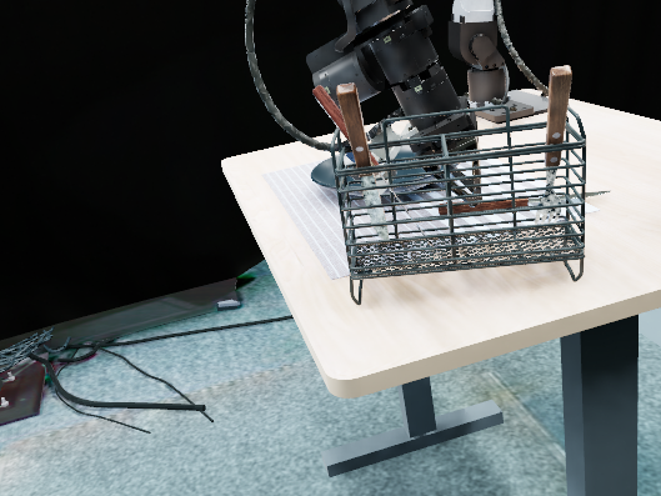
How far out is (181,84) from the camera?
208.8 cm

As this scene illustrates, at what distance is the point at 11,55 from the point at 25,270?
0.67 metres

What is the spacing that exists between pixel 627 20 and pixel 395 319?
7.277 ft

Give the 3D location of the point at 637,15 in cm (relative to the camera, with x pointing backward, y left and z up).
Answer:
(-243.0, -103.8, 78.3)

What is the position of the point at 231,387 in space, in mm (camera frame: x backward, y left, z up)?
(-1821, 255, -362)

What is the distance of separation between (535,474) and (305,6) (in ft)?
4.79

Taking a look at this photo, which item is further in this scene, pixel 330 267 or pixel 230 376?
pixel 230 376

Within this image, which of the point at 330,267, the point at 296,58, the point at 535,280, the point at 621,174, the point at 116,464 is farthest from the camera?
the point at 296,58

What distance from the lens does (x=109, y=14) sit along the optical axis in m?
1.93

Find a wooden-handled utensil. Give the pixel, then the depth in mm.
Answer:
[561,104], 533 mm

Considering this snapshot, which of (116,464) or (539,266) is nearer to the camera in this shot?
(539,266)

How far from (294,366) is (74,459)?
579 millimetres

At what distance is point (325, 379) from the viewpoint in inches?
22.03

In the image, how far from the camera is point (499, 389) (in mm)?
1615

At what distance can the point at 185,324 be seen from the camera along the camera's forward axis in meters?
2.21

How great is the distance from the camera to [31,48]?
1.90 metres

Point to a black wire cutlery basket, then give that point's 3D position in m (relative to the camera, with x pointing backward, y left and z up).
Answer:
(447, 159), at (-0.575, -0.095, 0.071)

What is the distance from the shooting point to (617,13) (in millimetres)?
2426

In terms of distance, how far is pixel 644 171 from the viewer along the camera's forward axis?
839 millimetres
